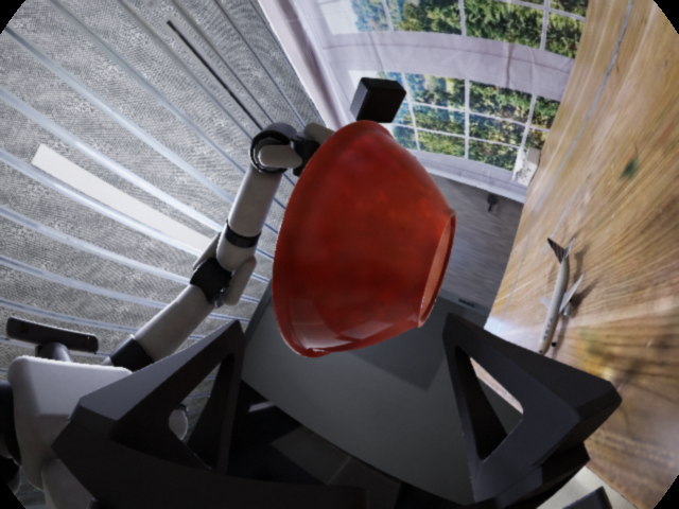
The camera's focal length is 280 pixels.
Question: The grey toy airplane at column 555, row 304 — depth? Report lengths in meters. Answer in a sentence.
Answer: The range from the camera to the grey toy airplane at column 555, row 304 is 0.250 meters.

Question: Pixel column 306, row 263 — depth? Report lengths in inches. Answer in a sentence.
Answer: The z-distance from the camera to pixel column 306, row 263 is 4.8 inches.

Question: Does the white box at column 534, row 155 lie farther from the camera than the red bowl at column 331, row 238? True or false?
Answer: True.

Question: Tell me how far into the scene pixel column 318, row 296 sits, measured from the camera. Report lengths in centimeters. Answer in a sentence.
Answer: The camera sees pixel column 318, row 296 at a depth of 12.5 centimeters.

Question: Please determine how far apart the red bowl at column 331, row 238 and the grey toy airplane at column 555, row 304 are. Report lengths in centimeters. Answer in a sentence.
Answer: The estimated distance from the grey toy airplane at column 555, row 304 to the red bowl at column 331, row 238 is 29.2 centimeters.

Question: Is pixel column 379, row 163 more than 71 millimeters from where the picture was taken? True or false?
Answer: True.

